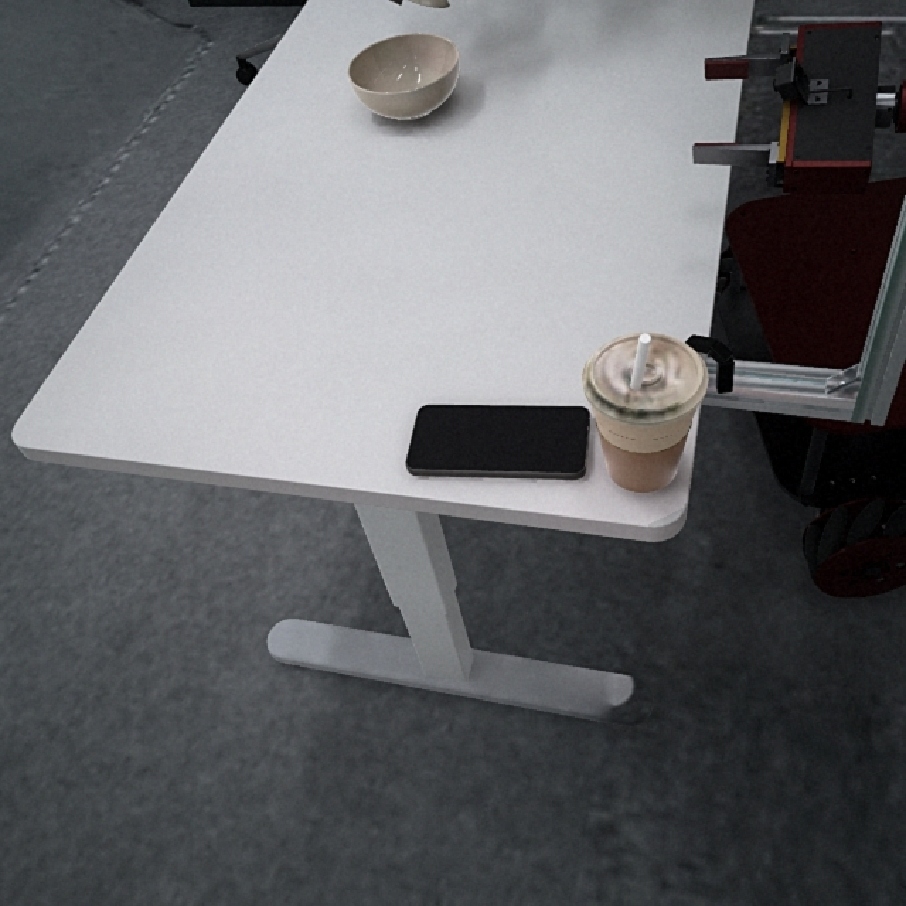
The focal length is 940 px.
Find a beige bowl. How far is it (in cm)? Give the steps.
Position in the image: (414, 68)
Opposite edges: (355, 94), (459, 59)
Span in pixels = √((459 - 355)² + (94 - 59)²) = 110 px
True span ≈ 14.4 cm
Distance from the camera = focal length × true span / span in pixels = 940 × 14.4 / 110 = 123.1 cm
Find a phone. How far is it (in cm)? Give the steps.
Position in the image: (518, 442)
Opposite edges: (410, 438), (588, 443)
Span in pixels = √((588 - 410)² + (443 - 438)²) = 178 px
True span ≈ 17.0 cm
Distance from the camera = focal length × true span / span in pixels = 940 × 17.0 / 178 = 89.8 cm
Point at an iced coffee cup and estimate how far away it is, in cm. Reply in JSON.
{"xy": [646, 455], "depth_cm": 77.8}
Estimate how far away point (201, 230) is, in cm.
118.9
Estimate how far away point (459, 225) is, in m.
1.12
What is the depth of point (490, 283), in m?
1.04
